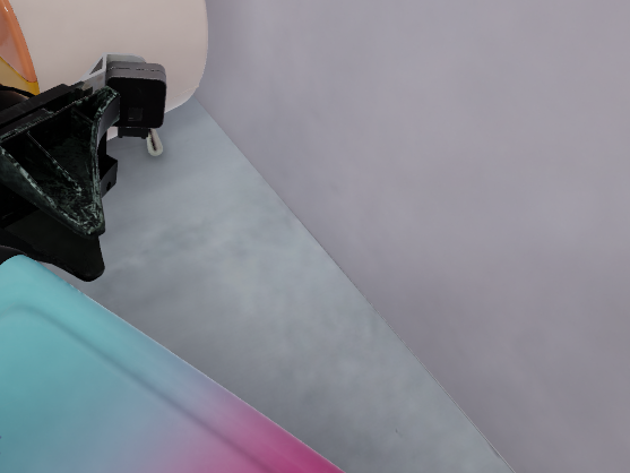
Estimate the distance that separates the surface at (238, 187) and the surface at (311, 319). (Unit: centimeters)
16.3
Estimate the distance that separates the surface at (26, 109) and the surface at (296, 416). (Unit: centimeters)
31.4
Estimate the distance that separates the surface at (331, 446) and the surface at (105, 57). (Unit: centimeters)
33.4
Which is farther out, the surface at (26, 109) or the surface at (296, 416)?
surface at (296, 416)
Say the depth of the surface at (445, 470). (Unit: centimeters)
65.2
